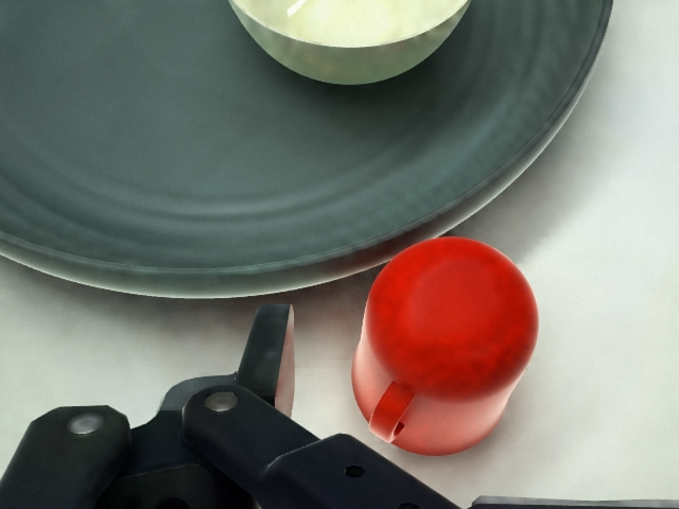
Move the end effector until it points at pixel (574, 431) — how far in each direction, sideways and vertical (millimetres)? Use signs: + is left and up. [-30, -46]
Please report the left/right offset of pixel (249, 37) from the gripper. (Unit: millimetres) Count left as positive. 67
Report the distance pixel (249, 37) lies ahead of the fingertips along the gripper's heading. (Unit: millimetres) 119
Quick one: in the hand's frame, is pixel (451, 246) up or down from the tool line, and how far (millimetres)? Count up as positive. 15
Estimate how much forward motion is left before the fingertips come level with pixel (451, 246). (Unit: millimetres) 9
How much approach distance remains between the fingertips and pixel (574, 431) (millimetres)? 31
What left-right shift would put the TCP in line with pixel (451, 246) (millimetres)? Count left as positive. 9
